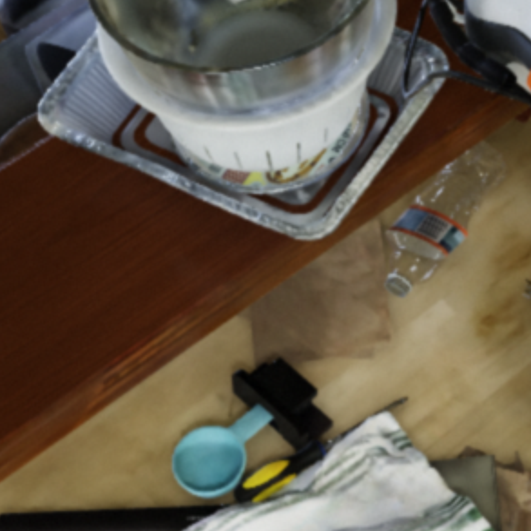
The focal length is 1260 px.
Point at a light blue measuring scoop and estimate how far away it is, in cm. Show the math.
Position in the image: (279, 406)
Opposite edges: (172, 466), (313, 384)
Size in the image = sqrt((313 - 172)^2 + (466 - 384)^2) = 163 px
Actual size ≈ 15.8 cm
Distance = focal length * actual size / size in the image = 1260 * 15.8 / 163 = 122.1 cm
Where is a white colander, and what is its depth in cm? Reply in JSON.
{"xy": [305, 131], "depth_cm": 111.4}
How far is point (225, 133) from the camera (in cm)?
109.6
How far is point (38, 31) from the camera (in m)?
2.168
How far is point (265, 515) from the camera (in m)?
1.191
